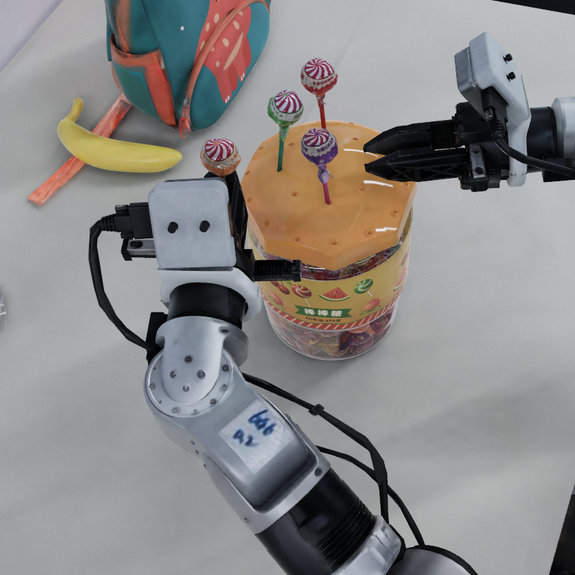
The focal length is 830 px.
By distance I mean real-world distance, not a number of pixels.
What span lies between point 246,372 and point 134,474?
14.8 centimetres

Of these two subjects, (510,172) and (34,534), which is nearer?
(510,172)

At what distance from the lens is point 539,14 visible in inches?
43.21

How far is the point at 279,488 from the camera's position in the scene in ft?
1.56

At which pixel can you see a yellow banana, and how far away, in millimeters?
(98, 152), 965 millimeters

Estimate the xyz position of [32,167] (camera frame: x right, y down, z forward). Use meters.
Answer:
(-0.310, -0.146, 1.005)

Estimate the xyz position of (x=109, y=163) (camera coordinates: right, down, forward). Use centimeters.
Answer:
(-20.8, -14.6, 96.7)

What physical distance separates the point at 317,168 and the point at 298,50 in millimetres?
461

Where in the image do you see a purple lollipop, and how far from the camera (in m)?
[312, 145], 0.606 m

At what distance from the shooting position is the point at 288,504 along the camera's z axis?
458 mm

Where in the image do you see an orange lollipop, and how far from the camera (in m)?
[225, 157], 0.573 m

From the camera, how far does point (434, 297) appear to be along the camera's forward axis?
87.3cm

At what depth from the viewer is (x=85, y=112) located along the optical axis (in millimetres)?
1050

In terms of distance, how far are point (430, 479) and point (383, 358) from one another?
0.13m

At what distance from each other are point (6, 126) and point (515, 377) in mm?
687

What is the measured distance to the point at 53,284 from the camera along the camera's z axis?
909 millimetres

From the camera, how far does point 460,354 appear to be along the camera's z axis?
0.83 meters

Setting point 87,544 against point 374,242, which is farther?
point 87,544

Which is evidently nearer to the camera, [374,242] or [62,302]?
[374,242]

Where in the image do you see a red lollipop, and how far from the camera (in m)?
(320, 79), 0.641 m

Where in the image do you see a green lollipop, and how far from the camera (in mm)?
[290, 108], 624 mm

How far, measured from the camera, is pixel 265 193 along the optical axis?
0.69 metres
